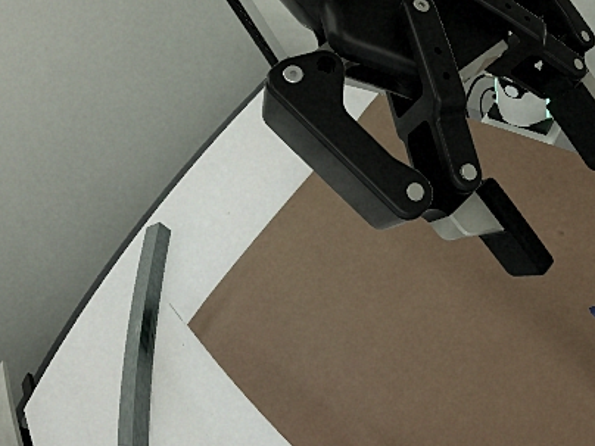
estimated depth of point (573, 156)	665 millimeters.
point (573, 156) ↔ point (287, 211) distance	651 millimeters.
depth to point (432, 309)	675 millimeters.
